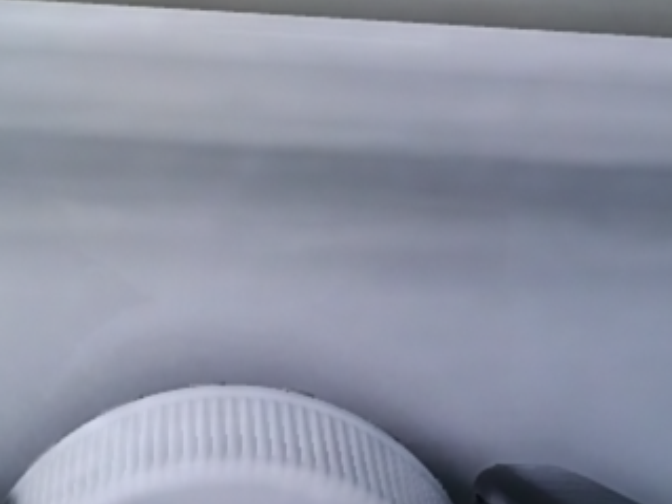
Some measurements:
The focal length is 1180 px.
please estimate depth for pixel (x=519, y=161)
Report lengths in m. approx. 0.086 m
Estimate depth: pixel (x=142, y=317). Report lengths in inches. approx. 3.7 in
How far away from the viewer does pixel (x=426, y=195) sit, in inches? approx. 3.5 in
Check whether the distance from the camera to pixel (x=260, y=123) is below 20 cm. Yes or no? yes
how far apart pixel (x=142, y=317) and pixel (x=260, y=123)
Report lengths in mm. approx. 21 mm
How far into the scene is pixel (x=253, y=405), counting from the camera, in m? approx. 0.086 m
